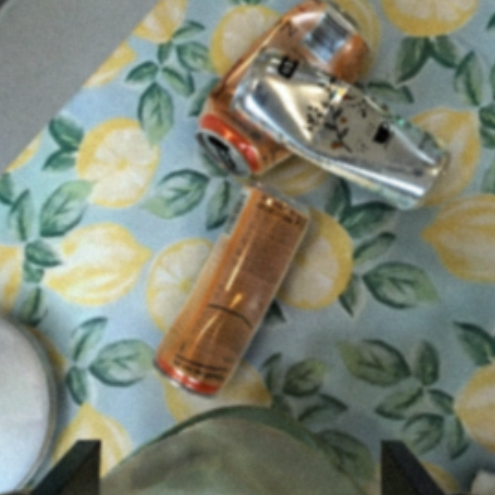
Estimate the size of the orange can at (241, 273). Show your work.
Physical span ≈ 15.1 cm
Edge pixels: (180, 389), (284, 193)
Span in the image = sqrt((284 - 180)^2 + (389 - 193)^2) = 222 px
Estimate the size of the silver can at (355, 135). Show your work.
Physical span ≈ 15.1 cm
Edge pixels: (244, 75), (441, 182)
Span in the image = sqrt((441 - 244)^2 + (182 - 75)^2) = 224 px
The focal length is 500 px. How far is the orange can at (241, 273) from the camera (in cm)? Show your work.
Distance = focal length * physical span / span in the image = 500 * 15.1 / 222 = 34.0 cm
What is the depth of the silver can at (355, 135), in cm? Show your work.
Distance = focal length * physical span / span in the image = 500 * 15.1 / 224 = 33.7 cm
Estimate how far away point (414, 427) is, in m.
0.364
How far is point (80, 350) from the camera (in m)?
0.405
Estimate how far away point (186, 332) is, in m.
0.346
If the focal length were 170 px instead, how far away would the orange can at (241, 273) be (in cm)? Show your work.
Distance = focal length * physical span / span in the image = 170 * 15.1 / 222 = 11.6 cm
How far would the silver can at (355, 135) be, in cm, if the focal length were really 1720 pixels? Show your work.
Distance = focal length * physical span / span in the image = 1720 * 15.1 / 224 = 115.9 cm
